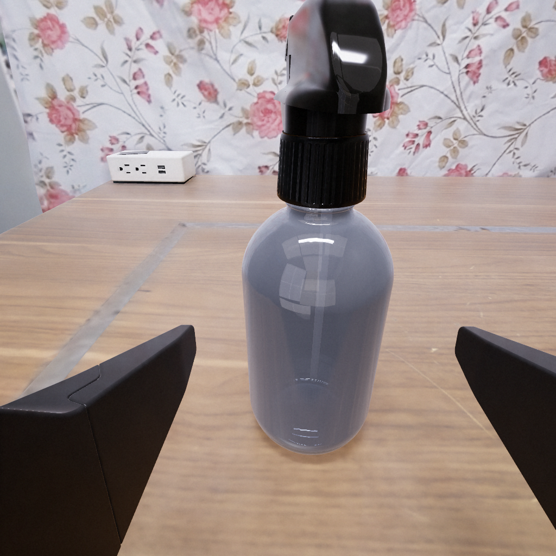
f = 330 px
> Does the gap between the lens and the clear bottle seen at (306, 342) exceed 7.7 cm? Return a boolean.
True
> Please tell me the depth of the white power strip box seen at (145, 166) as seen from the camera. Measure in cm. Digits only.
59.9
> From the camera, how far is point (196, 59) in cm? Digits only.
59.3
